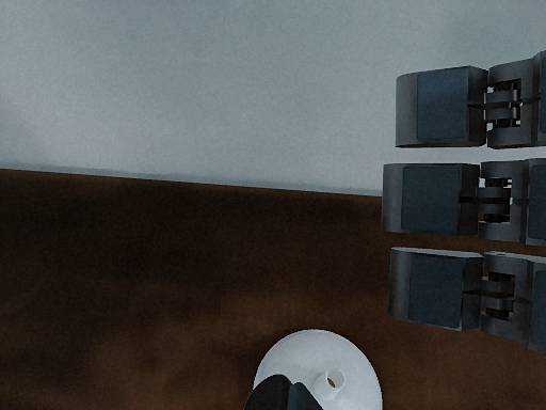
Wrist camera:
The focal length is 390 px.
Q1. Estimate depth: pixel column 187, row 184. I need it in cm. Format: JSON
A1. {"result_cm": 33.9}

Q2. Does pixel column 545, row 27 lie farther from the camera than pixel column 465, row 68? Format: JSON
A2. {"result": true}

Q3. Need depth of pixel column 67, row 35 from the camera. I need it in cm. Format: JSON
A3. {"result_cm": 23.6}

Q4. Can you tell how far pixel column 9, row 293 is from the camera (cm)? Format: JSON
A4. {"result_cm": 28.6}

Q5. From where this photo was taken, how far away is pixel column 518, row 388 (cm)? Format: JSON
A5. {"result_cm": 25.9}

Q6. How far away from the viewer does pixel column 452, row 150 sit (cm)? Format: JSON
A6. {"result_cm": 29.6}

